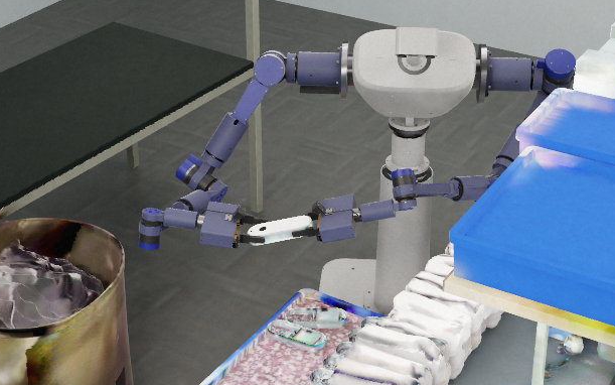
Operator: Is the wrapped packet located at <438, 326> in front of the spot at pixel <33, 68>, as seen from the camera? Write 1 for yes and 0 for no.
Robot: 1
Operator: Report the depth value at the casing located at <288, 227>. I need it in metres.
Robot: The camera is 2.98 meters from the casing located at <288, 227>.
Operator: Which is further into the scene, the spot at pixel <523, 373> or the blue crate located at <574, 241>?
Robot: the spot at pixel <523, 373>
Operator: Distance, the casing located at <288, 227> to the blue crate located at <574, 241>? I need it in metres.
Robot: The distance is about 0.85 meters.
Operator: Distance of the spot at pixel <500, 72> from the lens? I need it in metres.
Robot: Approximately 3.24 meters.
